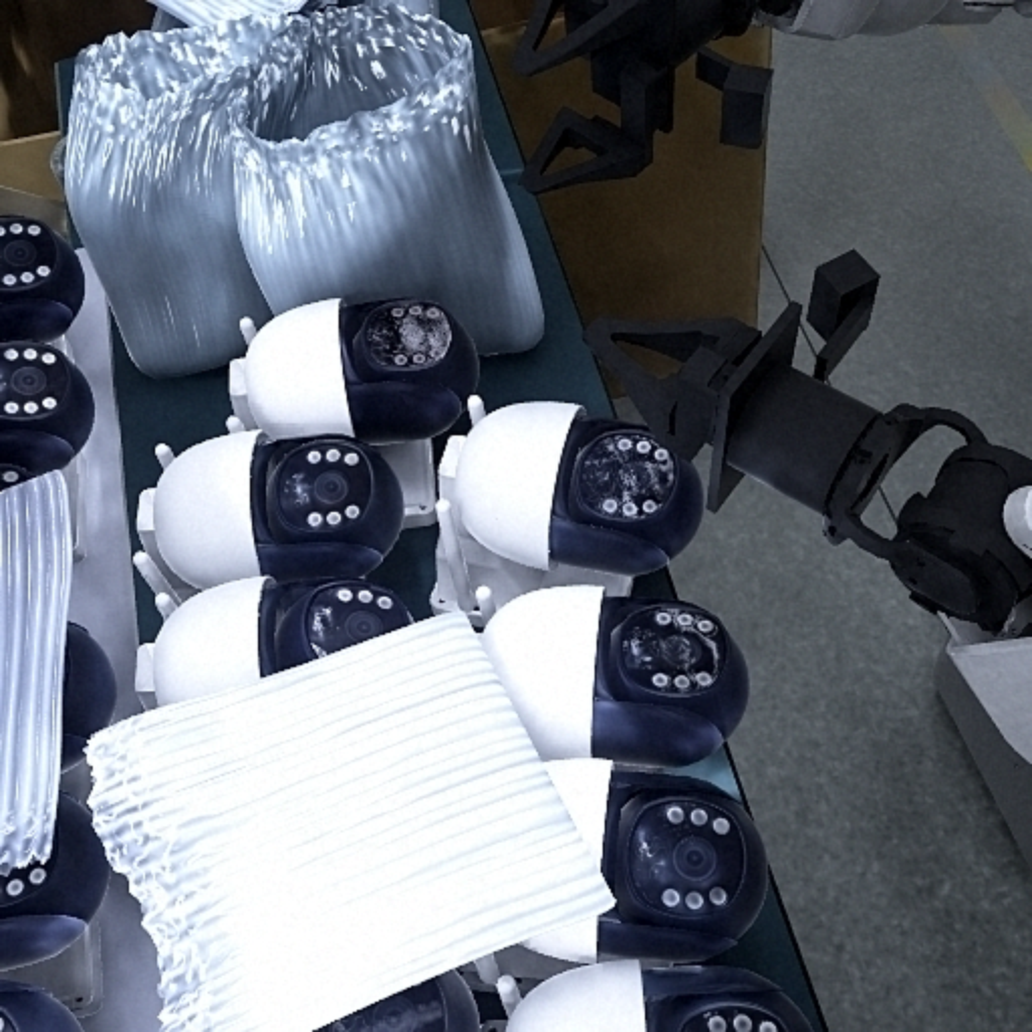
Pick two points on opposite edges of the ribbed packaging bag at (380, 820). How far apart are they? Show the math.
Actual span ≈ 22.5 cm
Opposite edges: (140, 900), (543, 767)
Apparent span = √((543 − 140)² + (900 − 767)²) = 424 px
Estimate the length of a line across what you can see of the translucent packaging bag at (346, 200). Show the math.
Actual span ≈ 19.3 cm
Opposite edges: (238, 230), (491, 160)
Apparent span = √((491 − 238)² + (230 − 160)²) = 263 px
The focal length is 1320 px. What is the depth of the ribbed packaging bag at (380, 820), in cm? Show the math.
Depth = focal length × actual span ÷ apparent span = 1320 × 22.5 ÷ 424 = 70.0 cm
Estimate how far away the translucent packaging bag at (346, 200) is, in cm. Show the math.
Depth = focal length × actual span ÷ apparent span = 1320 × 19.3 ÷ 263 = 96.9 cm
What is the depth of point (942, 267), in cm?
218.9
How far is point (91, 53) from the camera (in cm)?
104.4
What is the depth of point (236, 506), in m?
0.859
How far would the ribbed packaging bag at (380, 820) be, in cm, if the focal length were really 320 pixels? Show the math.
Depth = focal length × actual span ÷ apparent span = 320 × 22.5 ÷ 424 = 17.0 cm
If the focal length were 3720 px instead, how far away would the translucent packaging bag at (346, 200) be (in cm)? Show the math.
Depth = focal length × actual span ÷ apparent span = 3720 × 19.3 ÷ 263 = 273.0 cm
